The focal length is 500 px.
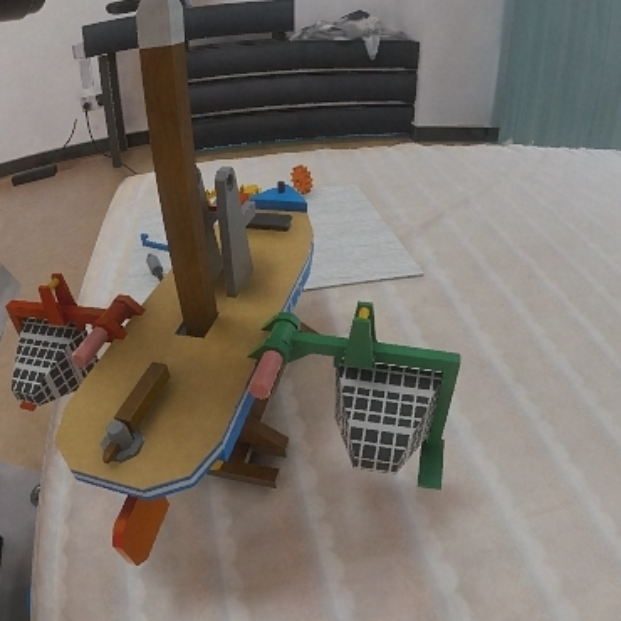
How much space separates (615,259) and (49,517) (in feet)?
2.797

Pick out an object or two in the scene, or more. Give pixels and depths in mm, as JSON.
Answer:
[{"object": "mast", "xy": [187, 234], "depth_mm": 319}]

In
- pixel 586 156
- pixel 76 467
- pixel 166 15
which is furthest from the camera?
pixel 586 156

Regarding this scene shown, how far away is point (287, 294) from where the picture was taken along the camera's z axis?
15.42 inches

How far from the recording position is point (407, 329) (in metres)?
0.568

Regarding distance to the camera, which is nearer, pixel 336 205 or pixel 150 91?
pixel 150 91

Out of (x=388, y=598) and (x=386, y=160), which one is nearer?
(x=388, y=598)

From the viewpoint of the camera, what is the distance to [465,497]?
381 millimetres

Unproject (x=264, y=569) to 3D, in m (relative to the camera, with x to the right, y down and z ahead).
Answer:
(-0.039, 0.195, 0.339)

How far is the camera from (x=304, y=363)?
527 millimetres

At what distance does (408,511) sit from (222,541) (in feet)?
0.504

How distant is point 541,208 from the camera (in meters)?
0.852

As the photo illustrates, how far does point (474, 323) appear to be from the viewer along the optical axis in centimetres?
57.4

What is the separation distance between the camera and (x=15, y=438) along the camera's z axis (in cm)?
95.1

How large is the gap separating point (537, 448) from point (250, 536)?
27.3cm

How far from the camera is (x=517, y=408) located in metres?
0.461

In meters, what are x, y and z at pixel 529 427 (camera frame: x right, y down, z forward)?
(0.213, 0.112, 0.440)

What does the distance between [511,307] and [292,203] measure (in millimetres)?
306
